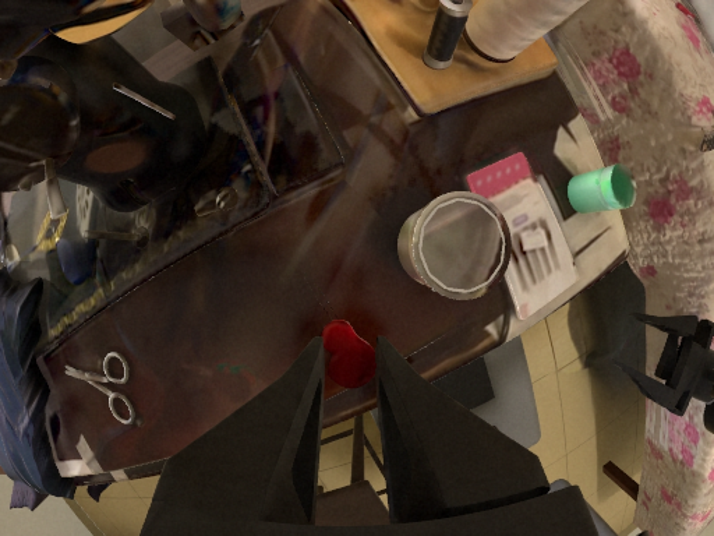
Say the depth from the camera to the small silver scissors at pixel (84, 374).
about 17.7 cm
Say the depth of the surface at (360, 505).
about 55.2 cm
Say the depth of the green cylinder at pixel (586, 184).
about 17.2 cm
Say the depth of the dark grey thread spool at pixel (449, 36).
about 14.1 cm
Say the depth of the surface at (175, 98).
about 15.5 cm
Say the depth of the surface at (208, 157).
about 18.2 cm
